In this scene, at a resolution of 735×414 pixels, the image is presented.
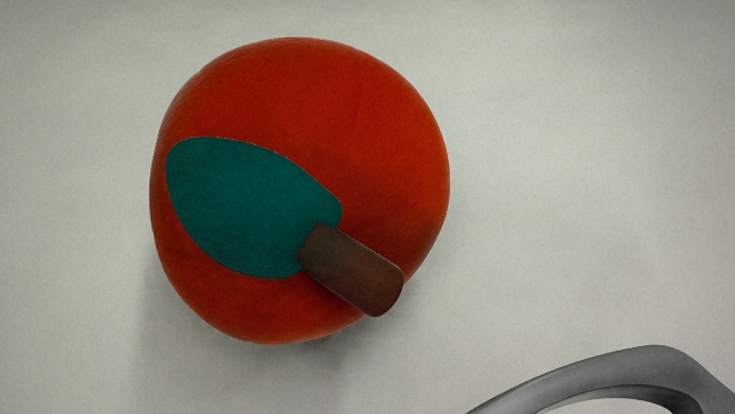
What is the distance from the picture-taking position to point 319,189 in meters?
0.133

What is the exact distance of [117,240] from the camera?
21.5 centimetres

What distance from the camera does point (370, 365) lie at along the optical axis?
0.600ft

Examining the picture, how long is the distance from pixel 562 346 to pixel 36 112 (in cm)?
21.6

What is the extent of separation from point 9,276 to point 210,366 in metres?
0.080

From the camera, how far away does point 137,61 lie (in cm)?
26.8

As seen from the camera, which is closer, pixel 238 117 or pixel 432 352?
pixel 238 117

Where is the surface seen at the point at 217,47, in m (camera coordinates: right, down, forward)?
(-0.064, -0.068, 0.269)

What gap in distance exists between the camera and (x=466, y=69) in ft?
0.819

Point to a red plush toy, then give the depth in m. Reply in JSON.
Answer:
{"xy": [252, 210], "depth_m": 0.129}

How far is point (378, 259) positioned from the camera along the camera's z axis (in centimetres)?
13.9

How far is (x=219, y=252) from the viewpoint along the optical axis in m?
0.131

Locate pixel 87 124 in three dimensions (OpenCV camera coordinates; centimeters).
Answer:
(-11.0, -3.2, 24.8)

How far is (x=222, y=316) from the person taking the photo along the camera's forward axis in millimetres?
141

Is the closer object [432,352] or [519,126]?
[432,352]

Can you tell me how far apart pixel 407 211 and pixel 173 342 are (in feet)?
0.289

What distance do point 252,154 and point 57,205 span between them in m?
0.129

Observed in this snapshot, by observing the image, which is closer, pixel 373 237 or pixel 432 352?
pixel 373 237
